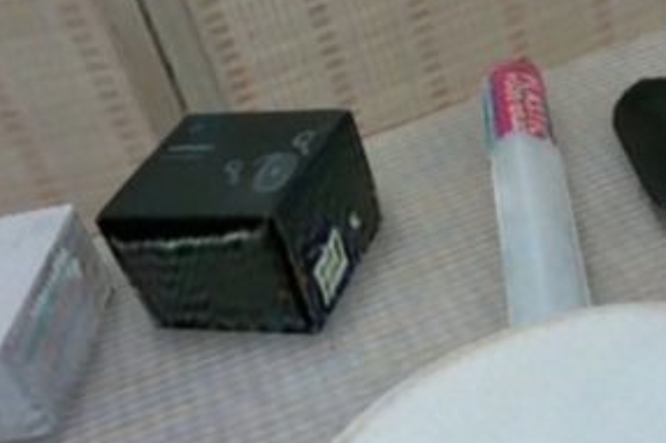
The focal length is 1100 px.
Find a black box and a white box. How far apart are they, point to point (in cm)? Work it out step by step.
Black box: pixel (281, 260), depth ≈ 55.9 cm
White box: pixel (26, 300), depth ≈ 56.5 cm
Offset across the image ≈ 13.4 cm
Depth offset = 56.5 - 55.9 = 0.6 cm
Distance = sqrt(offset across the image^2 + depth offset^2) = sqrt(13.4^2 + 0.6^2) = 13.4 cm
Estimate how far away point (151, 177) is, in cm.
60.3
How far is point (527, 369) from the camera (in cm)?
33.9
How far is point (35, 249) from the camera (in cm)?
60.0
